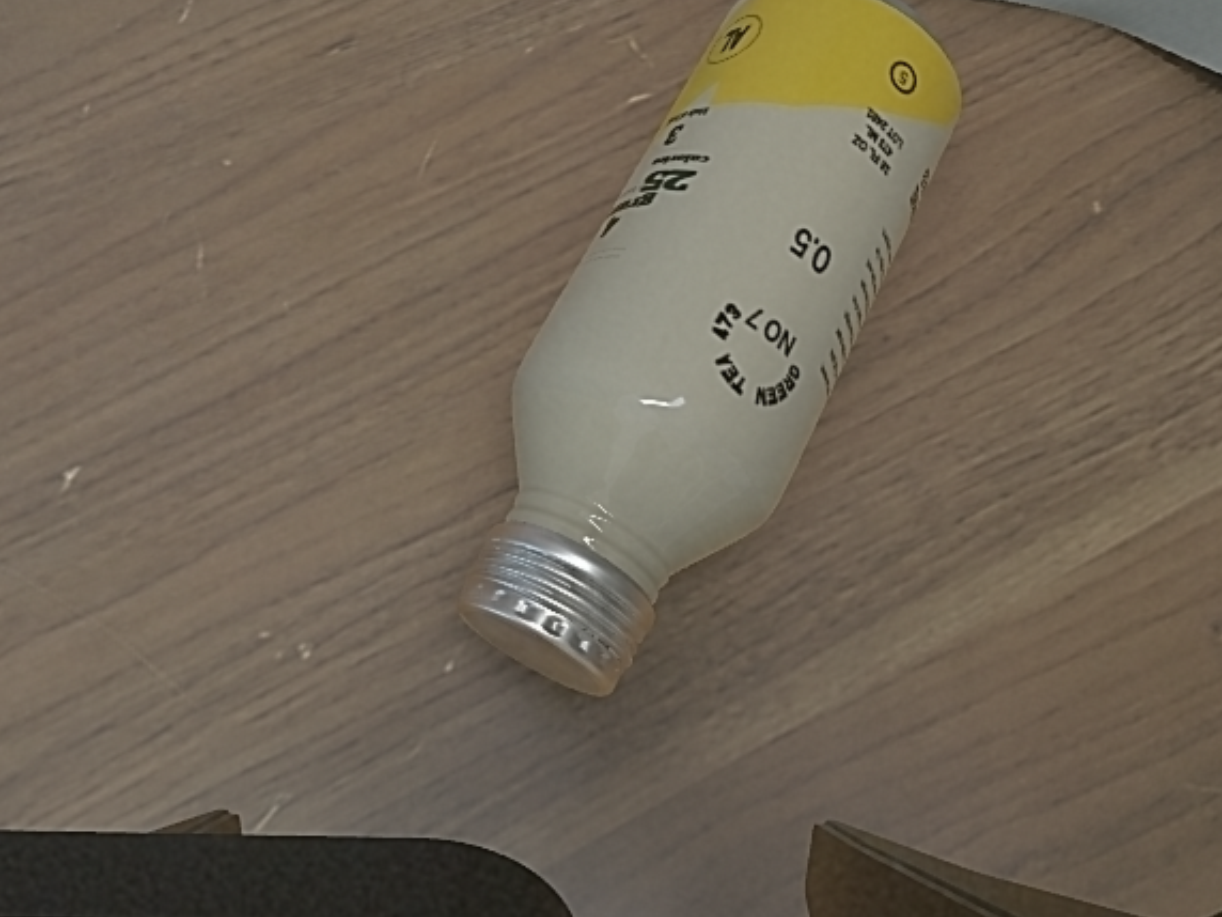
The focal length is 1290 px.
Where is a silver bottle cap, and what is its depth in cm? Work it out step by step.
Position in the image: (560, 588)
Edge pixels: (475, 562), (634, 656)
Span in the image = √((634 - 475)² + (656 - 562)²) = 185 px
Actual span ≈ 3.8 cm
Depth = focal length × actual span / span in the image = 1290 × 3.8 / 185 = 26.5 cm
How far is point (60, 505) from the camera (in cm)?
31.6
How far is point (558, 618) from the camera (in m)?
0.256
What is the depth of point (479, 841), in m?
0.285
